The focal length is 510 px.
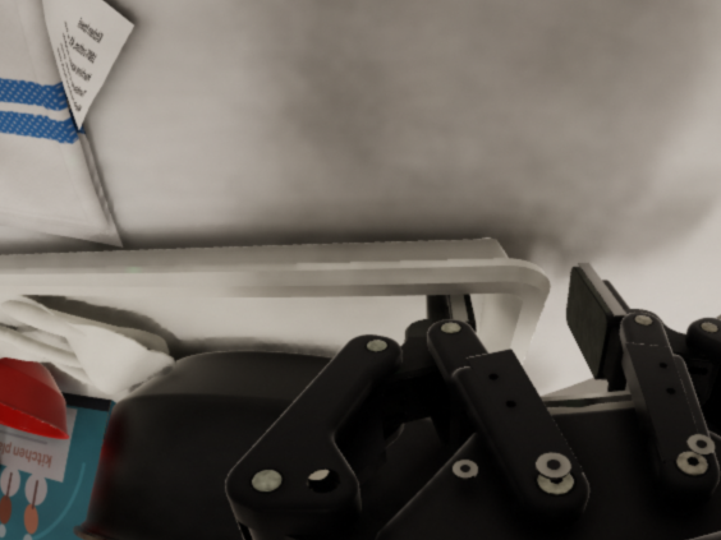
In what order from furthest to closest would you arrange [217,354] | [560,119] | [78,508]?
1. [78,508]
2. [217,354]
3. [560,119]

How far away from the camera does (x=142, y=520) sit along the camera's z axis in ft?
0.627

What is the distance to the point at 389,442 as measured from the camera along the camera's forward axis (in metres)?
0.125

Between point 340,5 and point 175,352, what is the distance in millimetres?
228

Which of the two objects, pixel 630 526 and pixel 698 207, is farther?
pixel 698 207

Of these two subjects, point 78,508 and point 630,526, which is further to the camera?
point 78,508

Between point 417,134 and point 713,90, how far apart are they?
0.080 metres

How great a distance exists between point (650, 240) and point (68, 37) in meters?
0.188

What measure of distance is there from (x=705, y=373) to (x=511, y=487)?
0.075 m

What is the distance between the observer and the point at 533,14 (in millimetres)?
93

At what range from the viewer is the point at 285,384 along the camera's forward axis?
226mm

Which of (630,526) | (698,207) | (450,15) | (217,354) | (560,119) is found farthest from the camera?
(217,354)

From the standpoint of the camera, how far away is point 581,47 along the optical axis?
0.099 m

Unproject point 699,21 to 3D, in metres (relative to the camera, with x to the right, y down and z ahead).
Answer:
(0.075, -0.055, 0.086)

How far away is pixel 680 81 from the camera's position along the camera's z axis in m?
0.101

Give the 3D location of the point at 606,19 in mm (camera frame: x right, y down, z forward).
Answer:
(53, -54, 91)

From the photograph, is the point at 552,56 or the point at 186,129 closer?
the point at 552,56

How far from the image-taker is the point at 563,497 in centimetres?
6.8

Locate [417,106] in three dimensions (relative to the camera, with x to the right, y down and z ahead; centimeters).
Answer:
(1.4, -4.0, 11.9)

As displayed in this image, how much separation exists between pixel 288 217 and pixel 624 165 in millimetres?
105

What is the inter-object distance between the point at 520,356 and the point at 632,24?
129mm

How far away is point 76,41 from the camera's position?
0.100 metres

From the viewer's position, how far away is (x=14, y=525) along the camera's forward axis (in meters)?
0.344
